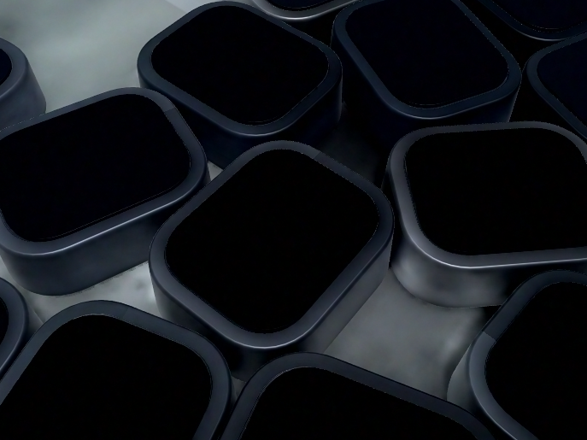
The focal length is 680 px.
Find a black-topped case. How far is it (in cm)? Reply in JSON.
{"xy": [48, 220], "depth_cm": 17.8}
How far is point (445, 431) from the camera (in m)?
0.147
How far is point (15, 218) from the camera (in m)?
0.178
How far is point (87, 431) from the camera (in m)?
0.145
